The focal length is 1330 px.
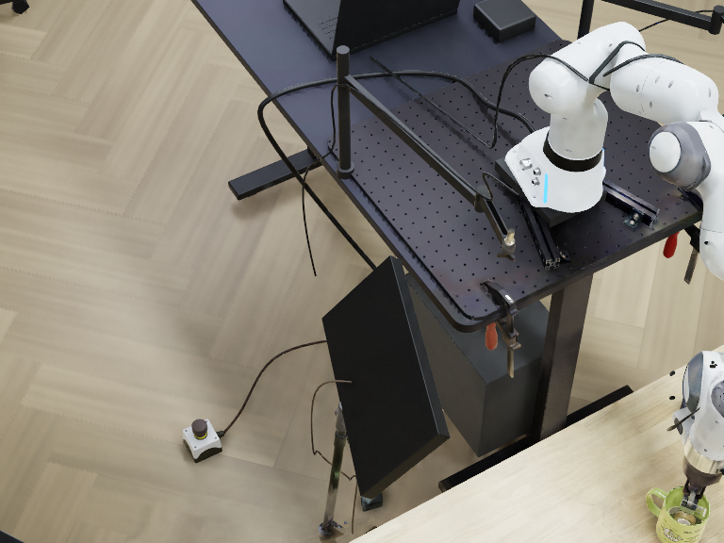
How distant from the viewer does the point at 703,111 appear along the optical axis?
90.69 inches

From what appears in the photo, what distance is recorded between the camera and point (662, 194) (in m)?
2.845

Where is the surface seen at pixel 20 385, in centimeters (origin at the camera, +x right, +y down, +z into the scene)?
(-91.8, 30.5, 358.4)

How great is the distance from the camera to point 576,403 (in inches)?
139.47

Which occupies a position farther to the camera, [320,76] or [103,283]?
[103,283]

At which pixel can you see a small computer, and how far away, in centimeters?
[501,20], 316.1 centimeters

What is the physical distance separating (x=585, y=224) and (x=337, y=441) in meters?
0.745

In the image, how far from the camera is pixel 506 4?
319.9 centimetres

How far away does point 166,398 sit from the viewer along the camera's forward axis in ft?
11.665

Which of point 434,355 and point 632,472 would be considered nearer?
point 632,472

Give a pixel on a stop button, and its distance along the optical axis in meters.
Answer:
[202, 436], 3.401 meters

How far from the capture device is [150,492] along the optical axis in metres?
3.371

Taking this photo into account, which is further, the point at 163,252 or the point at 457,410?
the point at 163,252

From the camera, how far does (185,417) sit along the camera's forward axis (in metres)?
3.517

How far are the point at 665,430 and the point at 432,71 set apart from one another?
0.991m

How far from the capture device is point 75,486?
133.16 inches

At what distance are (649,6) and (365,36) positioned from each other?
65.7 centimetres

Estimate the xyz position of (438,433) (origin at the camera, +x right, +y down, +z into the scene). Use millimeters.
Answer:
(124, 261, 2156)

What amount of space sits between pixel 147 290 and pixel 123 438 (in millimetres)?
496
